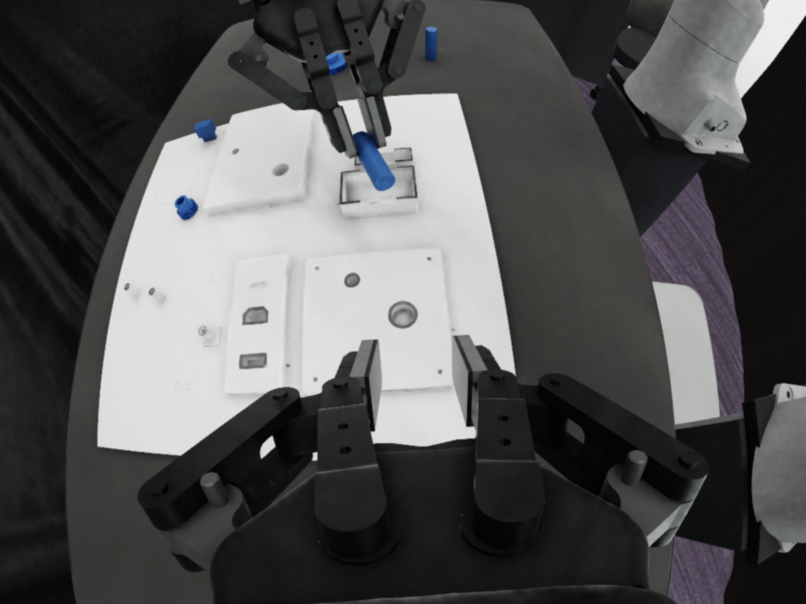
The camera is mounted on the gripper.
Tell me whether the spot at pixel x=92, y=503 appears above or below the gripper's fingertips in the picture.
In the picture, the spot at pixel x=92, y=503 is below the gripper's fingertips.
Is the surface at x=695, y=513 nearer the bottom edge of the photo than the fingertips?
Yes.
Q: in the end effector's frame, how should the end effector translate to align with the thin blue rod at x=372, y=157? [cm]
Just 2.6 centimeters to the left and 9.6 centimeters up.
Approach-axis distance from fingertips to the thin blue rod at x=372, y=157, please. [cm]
Still 10.8 centimeters.
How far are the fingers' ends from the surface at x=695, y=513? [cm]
Looks like 41.1 centimeters.
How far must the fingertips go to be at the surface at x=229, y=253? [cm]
I estimate 24.3 centimeters.
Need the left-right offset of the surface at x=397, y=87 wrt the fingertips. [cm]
It's 1.2 centimeters to the left.
